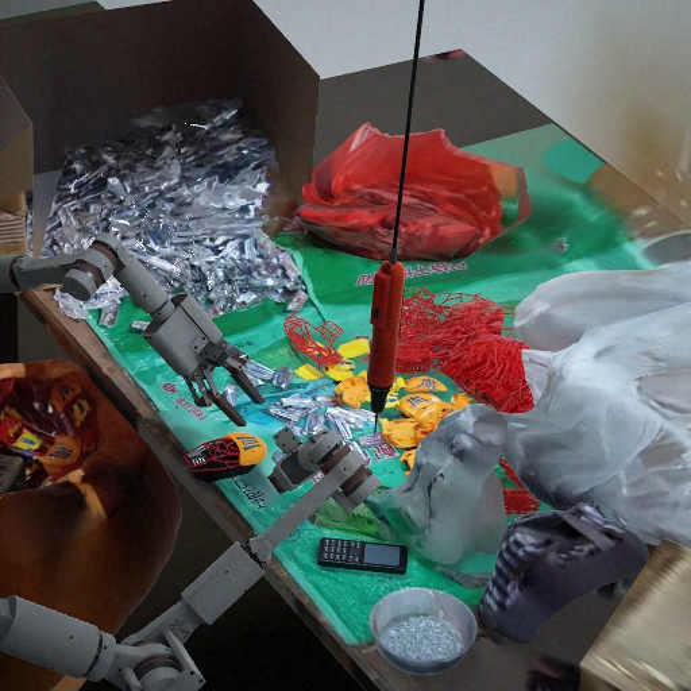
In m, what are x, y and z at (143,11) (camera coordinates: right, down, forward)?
(-0.350, -0.579, 3.680)

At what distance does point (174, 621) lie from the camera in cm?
263.2

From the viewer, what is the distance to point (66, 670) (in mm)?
2523

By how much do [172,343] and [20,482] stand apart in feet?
2.03

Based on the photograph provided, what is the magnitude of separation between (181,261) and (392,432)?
1.756 ft

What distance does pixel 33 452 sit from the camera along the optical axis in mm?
3508

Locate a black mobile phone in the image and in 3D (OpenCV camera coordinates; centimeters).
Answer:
[370, 554], at (3.5, 29.4, 299.2)

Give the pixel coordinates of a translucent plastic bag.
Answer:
[439,525]

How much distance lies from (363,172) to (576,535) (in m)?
0.94

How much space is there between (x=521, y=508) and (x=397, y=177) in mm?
689

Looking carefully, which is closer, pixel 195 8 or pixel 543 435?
pixel 543 435

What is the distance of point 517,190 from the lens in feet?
12.11

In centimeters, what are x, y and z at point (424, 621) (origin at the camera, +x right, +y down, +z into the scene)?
(10.7, 37.5, 288.3)

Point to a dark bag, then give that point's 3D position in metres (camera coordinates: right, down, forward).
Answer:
[605,549], at (0.340, 0.268, 2.783)

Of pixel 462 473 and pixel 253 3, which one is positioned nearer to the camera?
pixel 462 473

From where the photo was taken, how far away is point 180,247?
3.53 metres

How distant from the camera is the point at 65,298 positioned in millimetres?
3452

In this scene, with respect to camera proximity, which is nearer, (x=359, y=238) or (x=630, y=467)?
(x=630, y=467)

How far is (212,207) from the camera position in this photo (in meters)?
3.60

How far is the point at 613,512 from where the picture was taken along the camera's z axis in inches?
110.76
